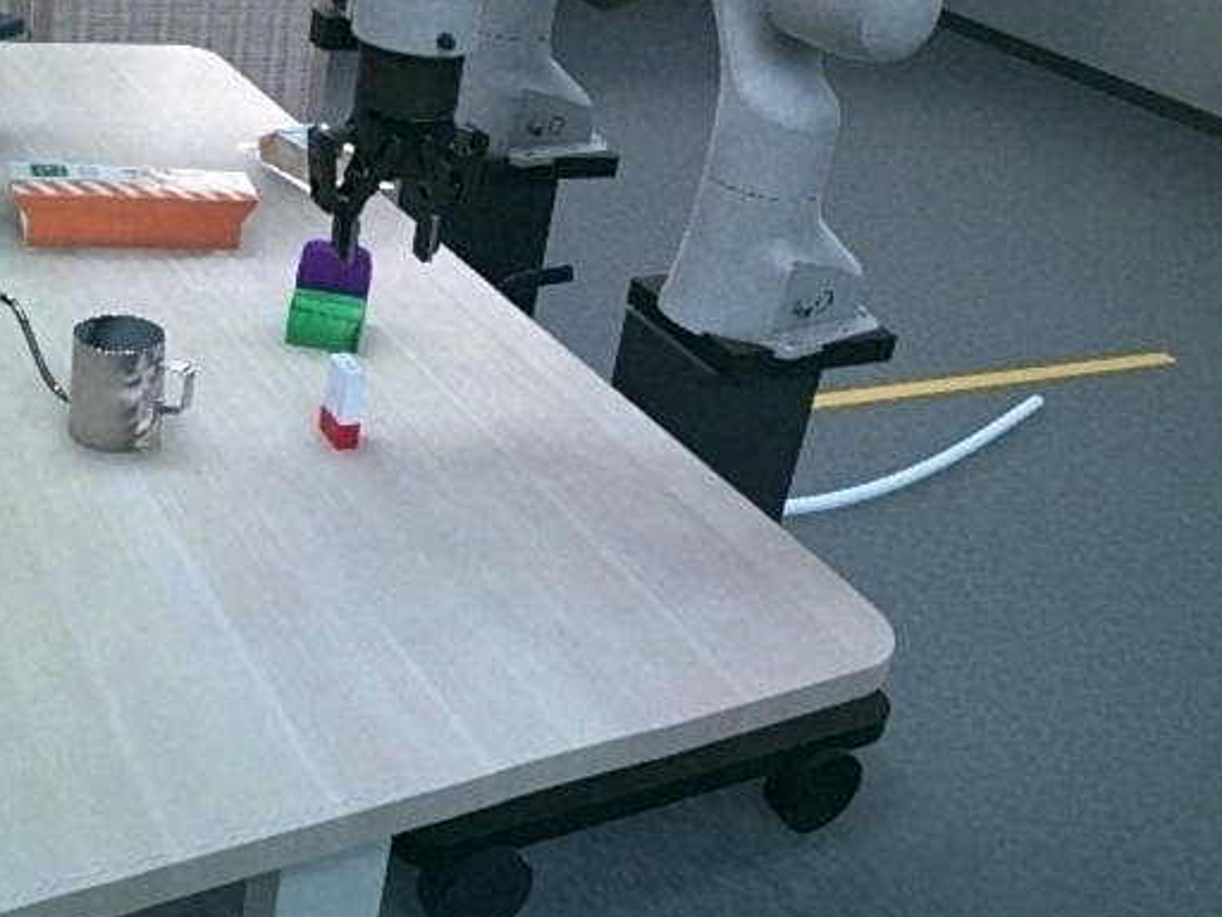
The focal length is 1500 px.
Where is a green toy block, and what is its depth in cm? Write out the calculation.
Pixel: (316, 309)
Opposite edges: (289, 315), (362, 327)
Size in the image = √((362 − 289)² + (327 − 315)²) = 74 px
Actual size ≈ 6.2 cm
Distance = focal length × actual size ÷ size in the image = 1500 × 6.2 ÷ 74 = 125.7 cm
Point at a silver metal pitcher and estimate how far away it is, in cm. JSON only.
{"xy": [99, 390], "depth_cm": 104.9}
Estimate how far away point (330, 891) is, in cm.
98.6
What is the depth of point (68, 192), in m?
1.357
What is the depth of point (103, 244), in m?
1.390
